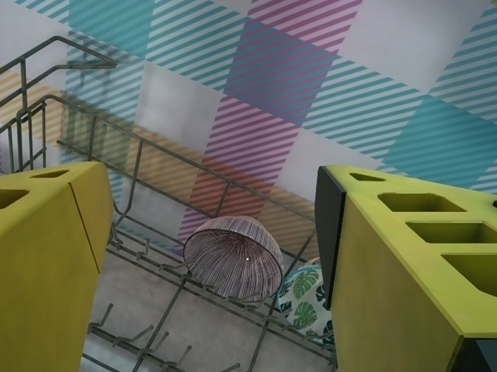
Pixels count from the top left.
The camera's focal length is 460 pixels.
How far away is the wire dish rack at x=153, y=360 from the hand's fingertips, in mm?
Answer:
426 mm
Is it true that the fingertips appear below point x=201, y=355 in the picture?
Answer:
No
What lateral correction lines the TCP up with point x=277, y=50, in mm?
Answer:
Right by 34 mm
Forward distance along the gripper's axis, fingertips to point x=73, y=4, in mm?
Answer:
388 mm
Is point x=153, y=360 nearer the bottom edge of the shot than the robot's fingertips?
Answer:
Yes
